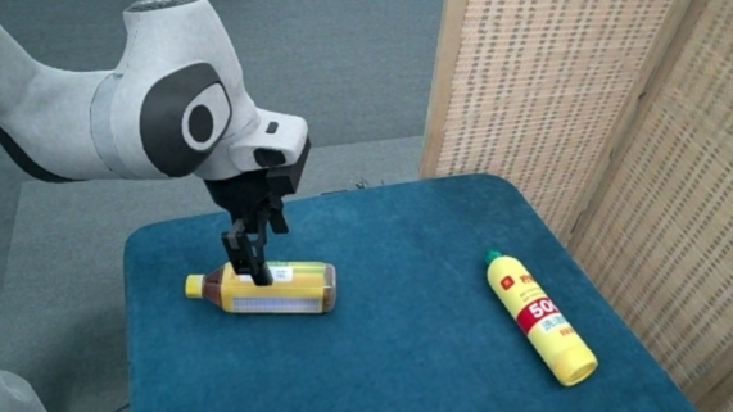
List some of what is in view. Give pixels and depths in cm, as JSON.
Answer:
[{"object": "yellow squeeze bottle", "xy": [507, 274], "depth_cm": 80.5}]

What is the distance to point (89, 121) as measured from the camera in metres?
0.44

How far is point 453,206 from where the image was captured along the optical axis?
0.99 m

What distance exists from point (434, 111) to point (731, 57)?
0.53 meters

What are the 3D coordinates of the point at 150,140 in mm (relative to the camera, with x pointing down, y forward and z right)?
(-52, 432, -169)

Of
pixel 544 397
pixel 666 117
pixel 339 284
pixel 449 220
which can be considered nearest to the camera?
pixel 544 397

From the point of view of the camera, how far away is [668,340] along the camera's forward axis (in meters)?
1.11

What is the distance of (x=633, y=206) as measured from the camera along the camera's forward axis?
117.7cm

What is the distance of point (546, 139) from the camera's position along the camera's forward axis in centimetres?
111.8

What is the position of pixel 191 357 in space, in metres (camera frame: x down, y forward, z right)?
(0.199, 0.723, -0.228)

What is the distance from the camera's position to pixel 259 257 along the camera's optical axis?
633 millimetres

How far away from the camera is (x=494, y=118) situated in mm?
1031

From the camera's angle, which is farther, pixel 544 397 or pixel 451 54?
pixel 451 54

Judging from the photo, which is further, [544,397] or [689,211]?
[689,211]

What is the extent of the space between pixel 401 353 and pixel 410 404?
0.08 metres

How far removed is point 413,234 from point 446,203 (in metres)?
0.11

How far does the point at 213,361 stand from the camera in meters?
0.72

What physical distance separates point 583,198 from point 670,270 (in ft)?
0.93
